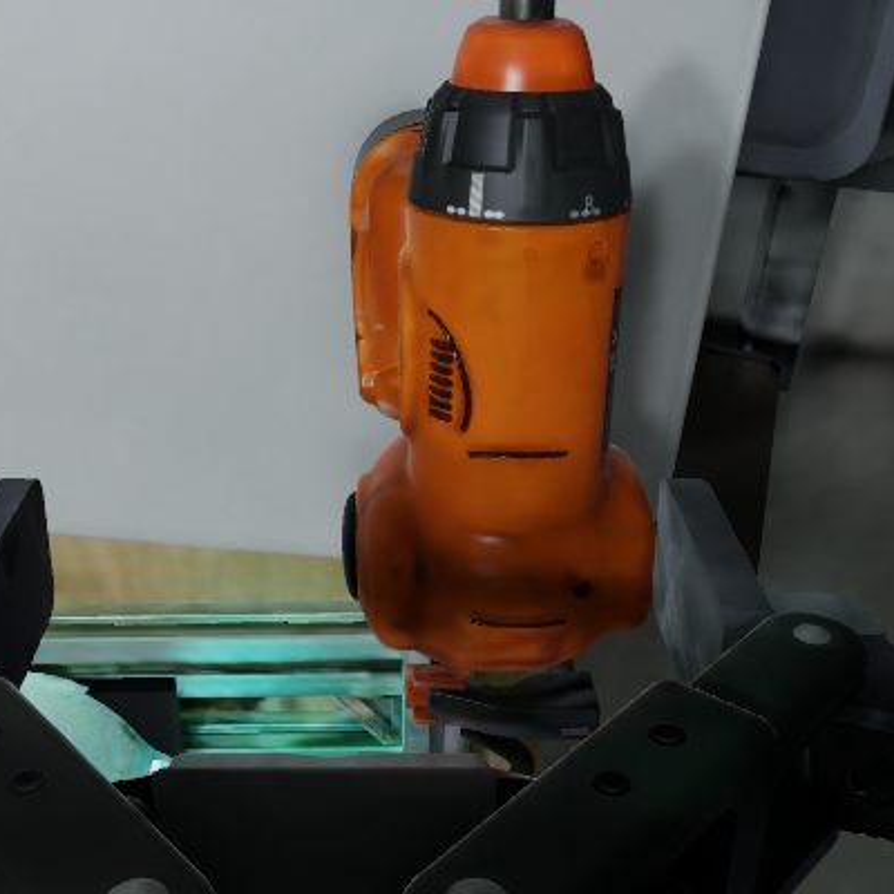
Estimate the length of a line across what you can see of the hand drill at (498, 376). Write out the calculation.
Actual span ≈ 14.8 cm
Edges: (498, 16), (498, 669)
Span in the image = 669 - 16 = 653 px
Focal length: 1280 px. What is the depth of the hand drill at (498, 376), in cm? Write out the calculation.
Distance from the camera = focal length × actual span / span in the image = 1280 × 14.8 / 653 = 29.0 cm
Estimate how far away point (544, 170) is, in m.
0.266
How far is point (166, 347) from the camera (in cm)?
53.9
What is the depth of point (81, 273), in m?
0.525
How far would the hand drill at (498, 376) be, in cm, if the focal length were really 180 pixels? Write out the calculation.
Distance from the camera = focal length × actual span / span in the image = 180 × 14.8 / 653 = 4.1 cm
